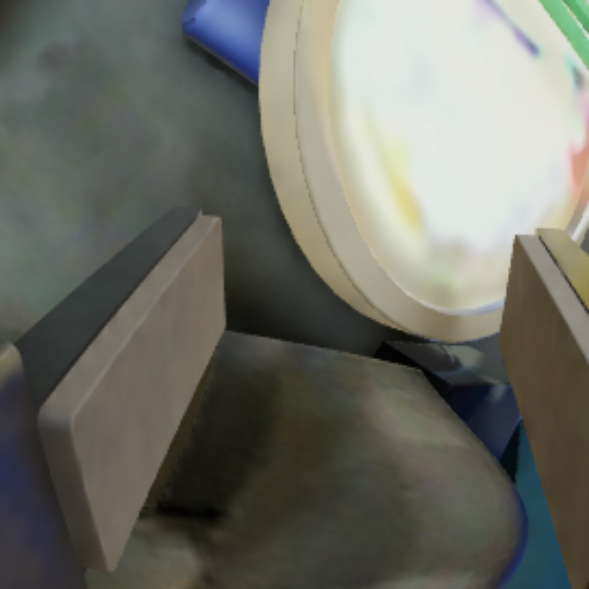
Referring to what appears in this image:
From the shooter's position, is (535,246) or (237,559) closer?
(535,246)

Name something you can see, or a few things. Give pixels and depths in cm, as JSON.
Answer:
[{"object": "blue pipe", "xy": [222, 3], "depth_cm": 9.7}]

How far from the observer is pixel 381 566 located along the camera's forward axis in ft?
0.332

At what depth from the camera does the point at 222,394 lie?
0.373 ft

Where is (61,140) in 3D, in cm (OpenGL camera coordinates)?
(-4.1, 2.7, -10.4)

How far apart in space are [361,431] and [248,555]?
0.031 meters

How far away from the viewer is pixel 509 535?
0.351ft

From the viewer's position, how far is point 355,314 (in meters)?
0.156

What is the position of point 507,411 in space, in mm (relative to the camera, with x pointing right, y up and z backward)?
(56, -32, -159)

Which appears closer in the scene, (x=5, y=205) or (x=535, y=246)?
(x=535, y=246)

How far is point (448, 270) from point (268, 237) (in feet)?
0.128

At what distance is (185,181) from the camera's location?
11.9 centimetres

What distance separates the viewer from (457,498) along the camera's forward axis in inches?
4.20

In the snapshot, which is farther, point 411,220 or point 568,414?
point 411,220

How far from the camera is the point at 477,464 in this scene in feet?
0.381

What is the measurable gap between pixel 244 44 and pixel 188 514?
8.2cm

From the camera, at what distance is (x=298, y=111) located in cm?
9.7

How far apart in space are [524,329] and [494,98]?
7.2 cm
